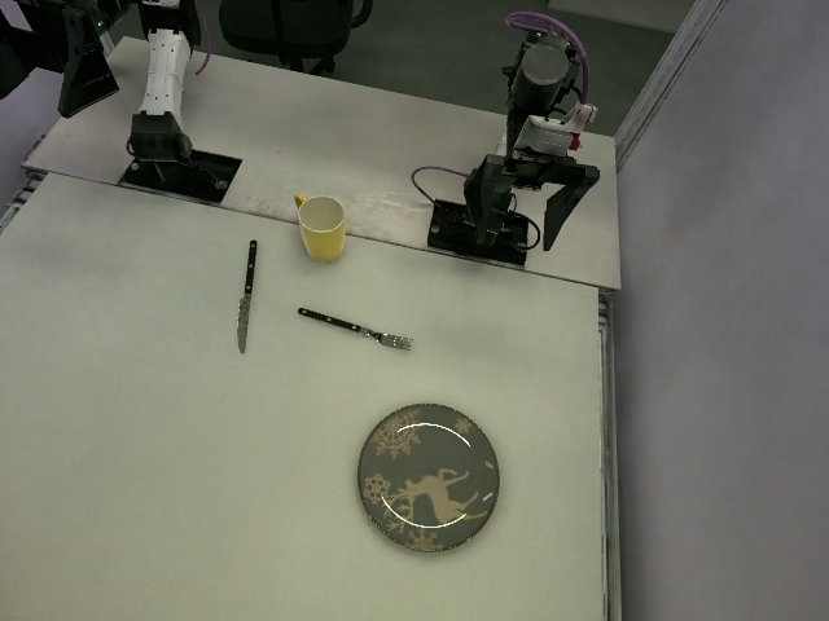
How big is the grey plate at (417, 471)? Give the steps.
Real size ~ 21.5 cm
Edges: (428, 403), (428, 552)
Size in the image = 552 - 403 = 149 px
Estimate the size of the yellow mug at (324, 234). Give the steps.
Real size ~ 11.8 cm
Edges: (317, 195), (330, 259)
Size in the image = sqrt((330 - 317)**2 + (259 - 195)**2) = 65 px
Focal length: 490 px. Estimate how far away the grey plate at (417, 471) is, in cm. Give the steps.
Distance from the camera = focal length * real size / size in the image = 490 * 21.5 / 149 = 70.7 cm
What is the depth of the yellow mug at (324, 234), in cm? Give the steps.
Distance from the camera = focal length * real size / size in the image = 490 * 11.8 / 65 = 89.0 cm
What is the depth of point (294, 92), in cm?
112.8
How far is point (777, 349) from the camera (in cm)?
54.0
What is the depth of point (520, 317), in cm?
90.6
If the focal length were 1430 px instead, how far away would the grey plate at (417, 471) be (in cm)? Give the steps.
Distance from the camera = focal length * real size / size in the image = 1430 * 21.5 / 149 = 206.3 cm
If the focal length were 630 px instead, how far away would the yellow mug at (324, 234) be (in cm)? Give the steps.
Distance from the camera = focal length * real size / size in the image = 630 * 11.8 / 65 = 114.4 cm
